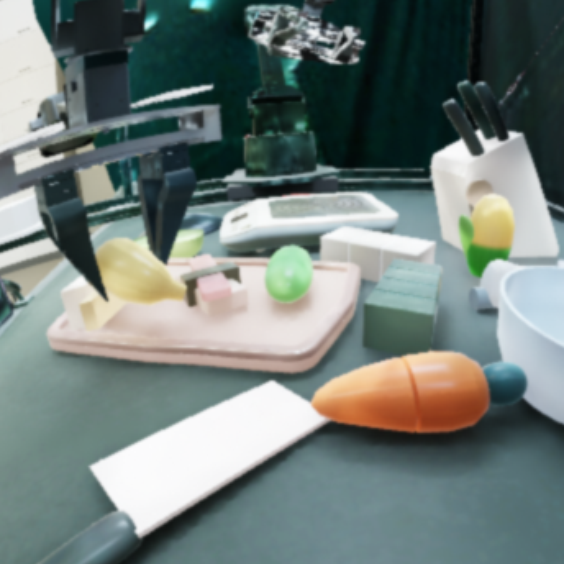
**Question:** Is the dark green box located at (x=400, y=291) or is the white flat utensil located at (x=225, y=436) the farther one from the camera?
**Answer:** dark green box

**Question:** Pick the nearer of the yellow banana located at (x=118, y=266) and the spot at (x=436, y=415).
**Answer:** spot at (x=436, y=415)

**Question:** how far away is the white flat utensil located at (x=225, y=436) from the orange carrot located at (x=461, y=395)
(in mm) Just the number.
**Answer:** 105

**Question:** How far is the yellow banana located at (x=118, y=266) from the dark green box located at (x=400, y=291) (mm)? Just the number.
**Answer:** 169

